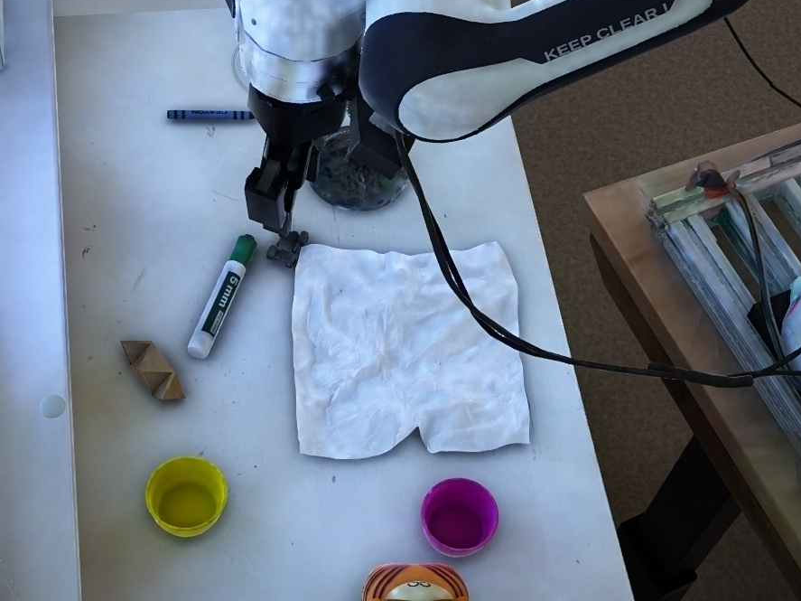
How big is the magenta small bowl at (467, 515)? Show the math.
Physical size ≈ 6.0 cm
Opposite edges: (430, 489), (485, 544)
Apparent size = √((485 - 430)² + (544 - 489)²) = 78 px
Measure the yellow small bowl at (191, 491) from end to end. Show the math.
Physical size ≈ 6.1 cm
Opposite edges: (158, 523), (215, 466)
Apparent size = √((215 - 158)² + (523 - 466)²) = 81 px
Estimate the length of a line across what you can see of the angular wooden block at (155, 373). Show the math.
Physical size ≈ 6.0 cm
Opposite edges: (131, 340), (174, 398)
Apparent size = √((174 - 131)² + (398 - 340)²) = 72 px
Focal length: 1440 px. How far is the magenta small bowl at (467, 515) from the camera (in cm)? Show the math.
Distance = focal length · physical size / apparent size = 1440 · 6.0 / 78 = 110.8 cm
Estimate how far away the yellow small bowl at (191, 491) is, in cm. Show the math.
Distance = focal length · physical size / apparent size = 1440 · 6.1 / 81 = 108.4 cm
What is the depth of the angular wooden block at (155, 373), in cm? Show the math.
Distance = focal length · physical size / apparent size = 1440 · 6.0 / 72 = 120.0 cm
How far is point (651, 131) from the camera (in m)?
2.772
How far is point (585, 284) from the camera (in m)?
2.564
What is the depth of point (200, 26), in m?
1.376
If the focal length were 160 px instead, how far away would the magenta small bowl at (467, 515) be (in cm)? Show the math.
Distance = focal length · physical size / apparent size = 160 · 6.0 / 78 = 12.3 cm
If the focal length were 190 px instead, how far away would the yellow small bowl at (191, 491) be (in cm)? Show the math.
Distance = focal length · physical size / apparent size = 190 · 6.1 / 81 = 14.3 cm
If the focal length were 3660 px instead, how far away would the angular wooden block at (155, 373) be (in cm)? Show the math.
Distance = focal length · physical size / apparent size = 3660 · 6.0 / 72 = 305.0 cm
